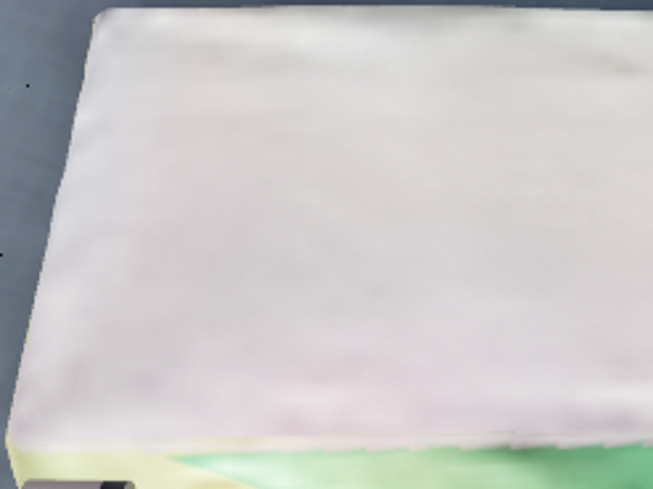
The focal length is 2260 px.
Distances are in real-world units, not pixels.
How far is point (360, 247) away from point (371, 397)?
0.02 metres

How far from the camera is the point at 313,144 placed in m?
0.25

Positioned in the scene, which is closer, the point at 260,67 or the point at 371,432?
the point at 371,432

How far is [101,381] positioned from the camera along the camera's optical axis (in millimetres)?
226

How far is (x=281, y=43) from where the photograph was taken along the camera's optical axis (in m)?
0.27

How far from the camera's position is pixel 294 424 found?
0.722 feet

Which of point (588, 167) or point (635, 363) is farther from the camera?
point (588, 167)

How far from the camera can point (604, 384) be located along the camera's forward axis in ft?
0.72

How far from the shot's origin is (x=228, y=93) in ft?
0.85

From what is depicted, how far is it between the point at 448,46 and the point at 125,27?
0.04 m

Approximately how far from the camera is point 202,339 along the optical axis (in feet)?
0.75

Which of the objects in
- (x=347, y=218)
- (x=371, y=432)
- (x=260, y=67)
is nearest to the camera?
(x=371, y=432)

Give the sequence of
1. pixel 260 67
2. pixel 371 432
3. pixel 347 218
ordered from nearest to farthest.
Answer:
pixel 371 432
pixel 347 218
pixel 260 67

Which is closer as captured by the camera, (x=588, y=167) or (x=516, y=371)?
(x=516, y=371)

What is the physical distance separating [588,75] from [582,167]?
0.055 feet

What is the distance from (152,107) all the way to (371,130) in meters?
0.03

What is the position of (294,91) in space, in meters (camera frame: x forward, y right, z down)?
(0.258, -0.004, -0.017)

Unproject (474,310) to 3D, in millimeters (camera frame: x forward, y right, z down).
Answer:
(229, 15, 7)

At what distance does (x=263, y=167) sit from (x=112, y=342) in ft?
0.10

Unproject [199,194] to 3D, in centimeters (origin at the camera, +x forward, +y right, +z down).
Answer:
(24.6, -1.4, -0.5)

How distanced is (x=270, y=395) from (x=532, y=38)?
0.06 meters

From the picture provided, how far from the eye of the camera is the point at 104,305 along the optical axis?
234mm

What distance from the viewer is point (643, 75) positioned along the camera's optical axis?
256 millimetres
